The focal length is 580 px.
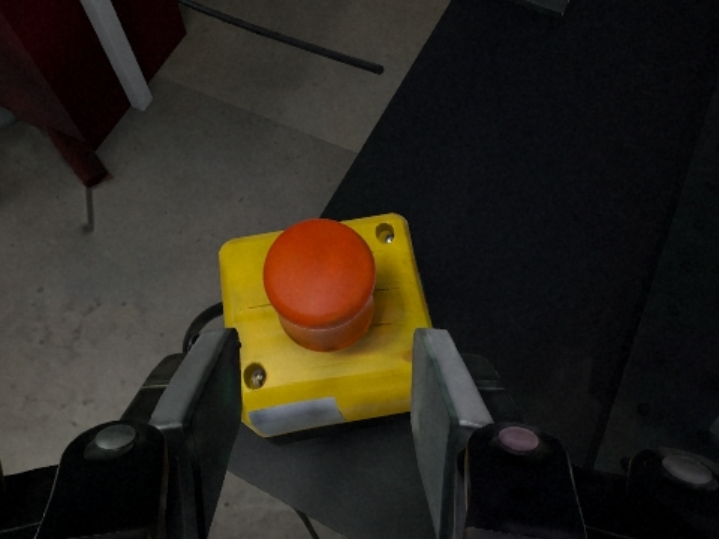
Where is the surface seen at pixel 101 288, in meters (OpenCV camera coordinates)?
(-0.499, 0.036, 1.111)

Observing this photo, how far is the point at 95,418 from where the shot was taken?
101.2cm

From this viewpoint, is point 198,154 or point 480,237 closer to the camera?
point 480,237

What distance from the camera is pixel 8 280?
1.11 m

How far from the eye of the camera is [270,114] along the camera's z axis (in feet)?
4.24

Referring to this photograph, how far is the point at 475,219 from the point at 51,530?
268mm

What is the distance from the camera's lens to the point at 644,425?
0.25 m

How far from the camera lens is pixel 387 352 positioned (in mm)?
210

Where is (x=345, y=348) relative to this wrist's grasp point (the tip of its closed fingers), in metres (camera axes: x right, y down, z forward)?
(0.002, 0.007, 0.086)

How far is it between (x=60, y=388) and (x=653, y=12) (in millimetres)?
1047

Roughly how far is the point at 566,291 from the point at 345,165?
99.0 cm

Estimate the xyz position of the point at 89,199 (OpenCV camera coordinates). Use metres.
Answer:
(-0.560, -0.144, 1.190)

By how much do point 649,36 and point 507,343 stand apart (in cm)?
22.4

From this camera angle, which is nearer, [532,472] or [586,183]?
[532,472]

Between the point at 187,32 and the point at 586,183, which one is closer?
the point at 586,183

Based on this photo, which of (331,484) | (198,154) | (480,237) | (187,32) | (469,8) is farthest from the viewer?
(187,32)

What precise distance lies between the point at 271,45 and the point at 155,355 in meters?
0.77

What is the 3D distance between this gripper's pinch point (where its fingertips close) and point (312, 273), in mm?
62

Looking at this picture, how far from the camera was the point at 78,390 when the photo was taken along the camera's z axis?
103.1 cm

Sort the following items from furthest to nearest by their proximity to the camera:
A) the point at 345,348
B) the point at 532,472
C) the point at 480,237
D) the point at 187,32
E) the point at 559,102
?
the point at 187,32
the point at 559,102
the point at 480,237
the point at 345,348
the point at 532,472

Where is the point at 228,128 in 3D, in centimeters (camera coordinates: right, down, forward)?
(-28.8, -31.1, 127.3)

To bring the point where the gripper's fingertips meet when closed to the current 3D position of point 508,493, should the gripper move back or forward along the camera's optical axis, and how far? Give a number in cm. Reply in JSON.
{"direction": "back", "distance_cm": 5.5}

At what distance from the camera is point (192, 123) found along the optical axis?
1275mm

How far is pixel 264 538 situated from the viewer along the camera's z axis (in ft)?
3.10

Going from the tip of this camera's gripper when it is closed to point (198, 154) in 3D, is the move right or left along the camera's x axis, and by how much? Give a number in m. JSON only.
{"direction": "left", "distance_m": 0.339}

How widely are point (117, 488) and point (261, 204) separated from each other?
115.7 cm

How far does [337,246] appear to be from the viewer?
183mm
